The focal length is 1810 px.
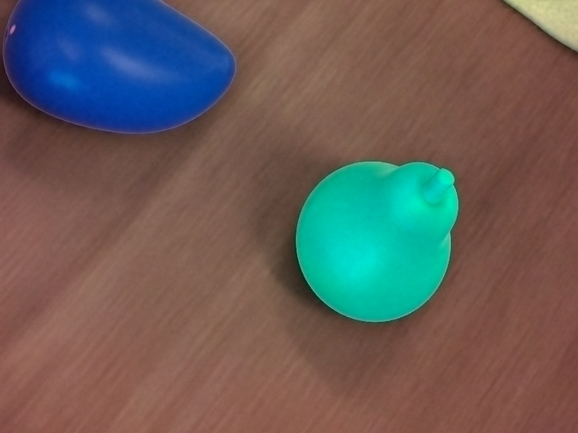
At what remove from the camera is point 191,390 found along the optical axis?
455mm

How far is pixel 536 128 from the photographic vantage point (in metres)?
0.53

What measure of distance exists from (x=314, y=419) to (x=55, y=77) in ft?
0.36

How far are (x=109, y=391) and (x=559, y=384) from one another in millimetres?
134

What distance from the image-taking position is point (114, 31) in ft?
1.43

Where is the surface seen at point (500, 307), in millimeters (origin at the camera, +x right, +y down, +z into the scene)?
(59, 25, 505)

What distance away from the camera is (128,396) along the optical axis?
1.465 feet

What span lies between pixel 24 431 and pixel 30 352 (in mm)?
20

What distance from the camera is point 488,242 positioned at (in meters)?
0.51

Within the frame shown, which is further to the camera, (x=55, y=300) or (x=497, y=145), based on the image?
(x=497, y=145)

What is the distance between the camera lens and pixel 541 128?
53.3 cm

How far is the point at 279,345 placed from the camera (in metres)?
0.47

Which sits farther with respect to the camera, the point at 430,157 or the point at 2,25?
the point at 430,157

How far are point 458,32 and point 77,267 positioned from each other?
14.6cm

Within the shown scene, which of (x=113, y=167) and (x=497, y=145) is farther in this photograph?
(x=497, y=145)

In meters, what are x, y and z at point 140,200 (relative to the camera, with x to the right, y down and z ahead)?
(-0.038, -0.004, 0.466)

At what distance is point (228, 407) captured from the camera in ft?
1.50
